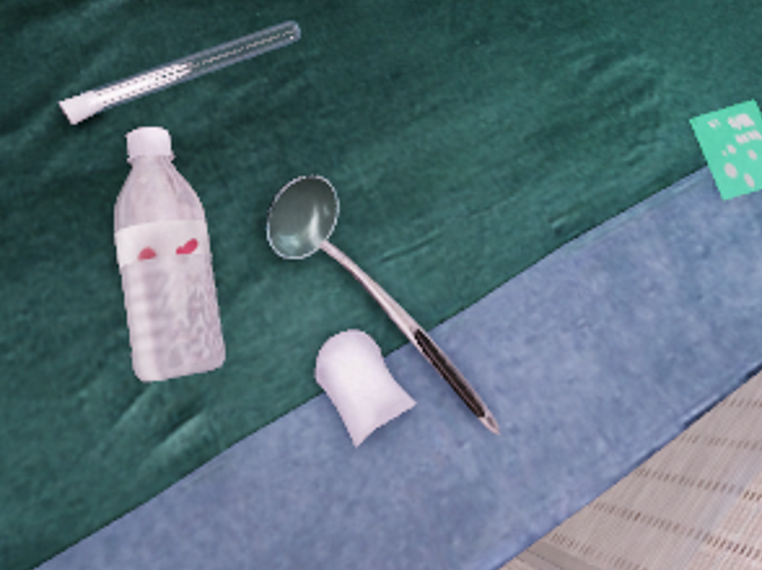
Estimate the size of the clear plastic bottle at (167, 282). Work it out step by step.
True size: about 17.2 cm
Edge pixels: (150, 155), (181, 375)
Size in the image = sqrt((181 - 150)^2 + (375 - 155)^2) = 222 px
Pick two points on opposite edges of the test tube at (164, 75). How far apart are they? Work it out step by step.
True size: about 19.1 cm
Edge pixels: (88, 103), (300, 26)
Size in the image = sqrt((300 - 88)^2 + (103 - 26)^2) = 226 px
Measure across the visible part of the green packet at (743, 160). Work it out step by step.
True size: about 10.1 cm
Edge pixels: (722, 109), (756, 191)
Size in the image = sqrt((756 - 722)^2 + (191 - 109)^2) = 89 px
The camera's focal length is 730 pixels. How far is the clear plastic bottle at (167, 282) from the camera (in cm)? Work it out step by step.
Distance = focal length * true size / size in the image = 730 * 17.2 / 222 = 56.6 cm
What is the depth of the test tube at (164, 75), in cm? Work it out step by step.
Distance = focal length * true size / size in the image = 730 * 19.1 / 226 = 61.7 cm
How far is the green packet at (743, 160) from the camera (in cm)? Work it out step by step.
Distance = focal length * true size / size in the image = 730 * 10.1 / 89 = 82.8 cm
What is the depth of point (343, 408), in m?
0.62
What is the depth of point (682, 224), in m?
0.79
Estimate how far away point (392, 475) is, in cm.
63.8
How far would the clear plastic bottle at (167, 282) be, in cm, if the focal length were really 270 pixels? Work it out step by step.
Distance = focal length * true size / size in the image = 270 * 17.2 / 222 = 20.9 cm
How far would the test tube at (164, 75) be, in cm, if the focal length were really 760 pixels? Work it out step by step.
Distance = focal length * true size / size in the image = 760 * 19.1 / 226 = 64.2 cm
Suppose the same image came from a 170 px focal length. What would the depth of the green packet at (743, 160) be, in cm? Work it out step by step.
Distance = focal length * true size / size in the image = 170 * 10.1 / 89 = 19.3 cm
